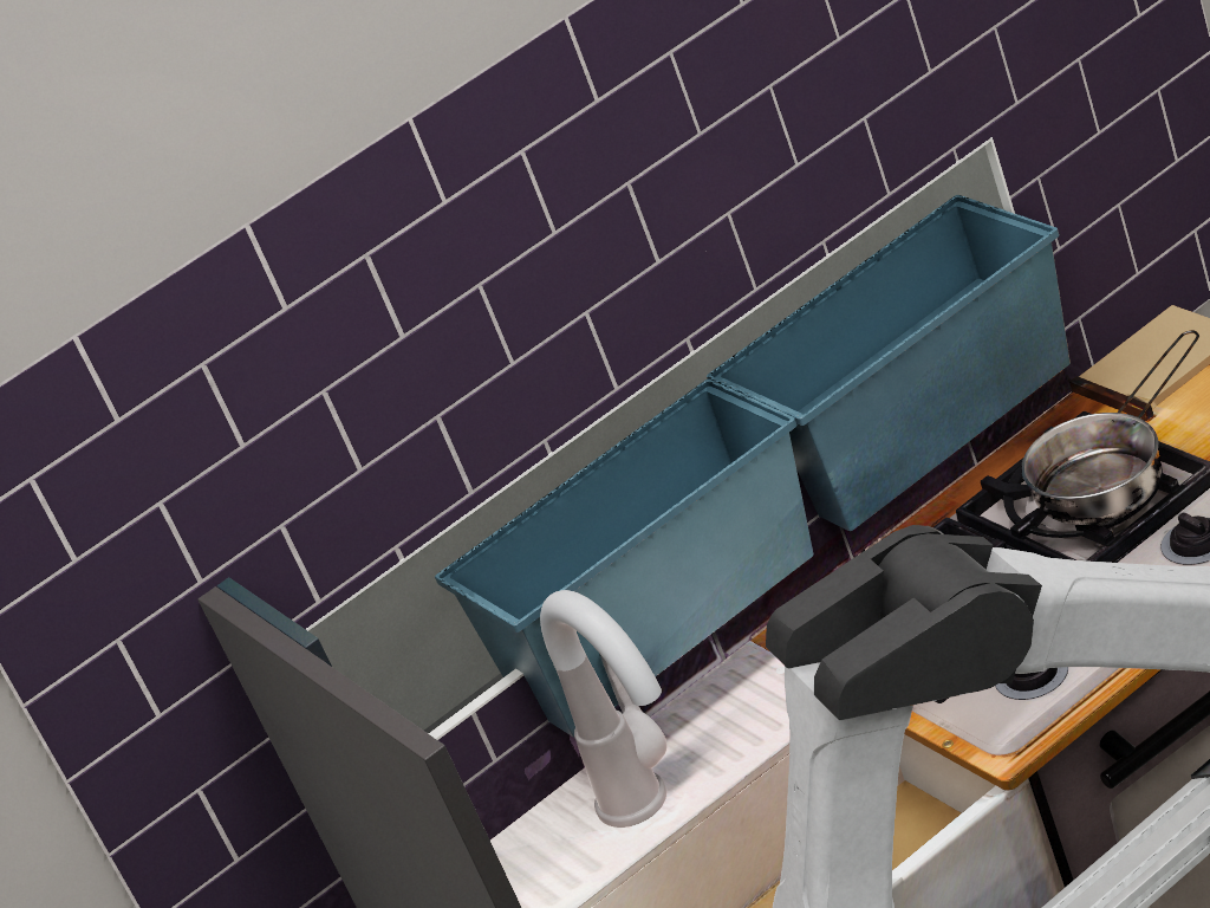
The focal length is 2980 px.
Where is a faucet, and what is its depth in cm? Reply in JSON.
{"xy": [613, 787], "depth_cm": 204.6}
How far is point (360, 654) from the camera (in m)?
3.415
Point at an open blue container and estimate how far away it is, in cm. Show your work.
Position in the image: (866, 345)
Endpoints: (855, 268), (980, 432)
Apparent size = √((980 − 855)² + (432 − 268)²) = 206 px
Physical size ≈ 15.3 cm
Distance from the camera = focal length × physical size ÷ apparent size = 2980 × 15.3 ÷ 206 = 221.3 cm
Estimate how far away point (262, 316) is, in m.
1.865
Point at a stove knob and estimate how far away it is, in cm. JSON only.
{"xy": [1191, 531], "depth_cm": 209.1}
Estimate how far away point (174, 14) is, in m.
1.775
